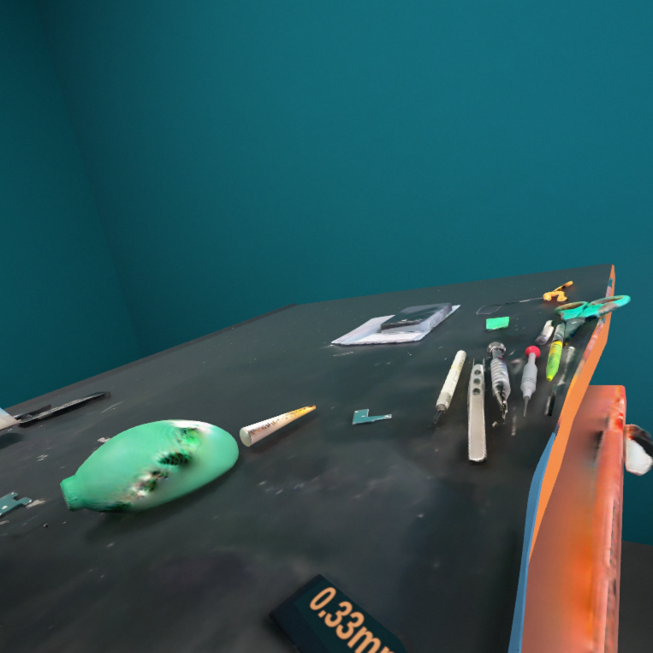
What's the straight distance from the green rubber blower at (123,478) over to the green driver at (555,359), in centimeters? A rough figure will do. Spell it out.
Thirty-one centimetres.
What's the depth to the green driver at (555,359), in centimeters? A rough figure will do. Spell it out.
Thirty-four centimetres.
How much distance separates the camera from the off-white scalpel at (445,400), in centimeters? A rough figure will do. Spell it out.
Thirty centimetres.
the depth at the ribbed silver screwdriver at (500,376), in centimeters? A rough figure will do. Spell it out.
Thirty-two centimetres.
